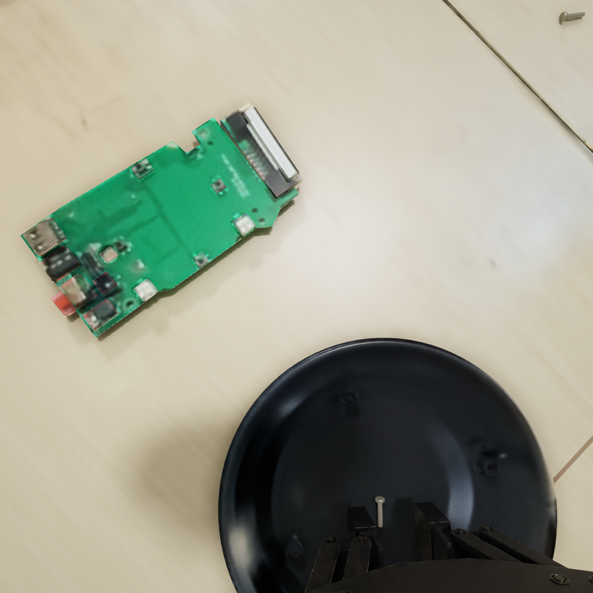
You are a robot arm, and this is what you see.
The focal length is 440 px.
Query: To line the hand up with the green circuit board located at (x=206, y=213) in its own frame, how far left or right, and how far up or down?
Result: 8.0 centimetres to the left; 13.6 centimetres up
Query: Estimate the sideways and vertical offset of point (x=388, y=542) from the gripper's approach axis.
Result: 0.4 centimetres to the right; 1.5 centimetres down
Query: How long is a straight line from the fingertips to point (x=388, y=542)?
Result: 2.5 centimetres
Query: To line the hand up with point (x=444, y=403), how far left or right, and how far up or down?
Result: 3.2 centimetres to the right; 4.8 centimetres up
